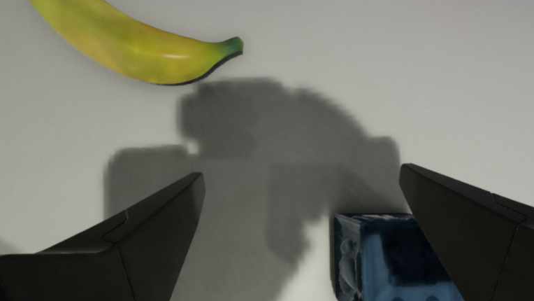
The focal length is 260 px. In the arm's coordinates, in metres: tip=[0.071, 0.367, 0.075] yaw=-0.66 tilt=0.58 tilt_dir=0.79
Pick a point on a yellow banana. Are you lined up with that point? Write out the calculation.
Yellow banana: at (158, 63)
Going straight down, the gripper lands at: (287, 183)
Gap right in the picture ≈ -0.081 m
Gap up in the picture ≈ 0.076 m
Picture right, in the arm's axes = (cos(yaw), sin(yaw)) = (cos(-0.66), sin(-0.66)) = (0.790, -0.613)
Picture up, in the arm's axes = (-sin(yaw), cos(yaw)) = (0.613, 0.790)
Move = gap right × picture right + gap up × picture up = -0.081 × (0.790, -0.613) + 0.076 × (0.613, 0.790) = (-0.017, 0.110) m
Target = tip + move = (0.071, 0.367) + (-0.017, 0.110) = (0.054, 0.477) m
Distance to move = √((-0.017)² + 0.110²) = 0.111 m
Lined up (within 0.02 m)? 0.111 ≥ 0.02, so no
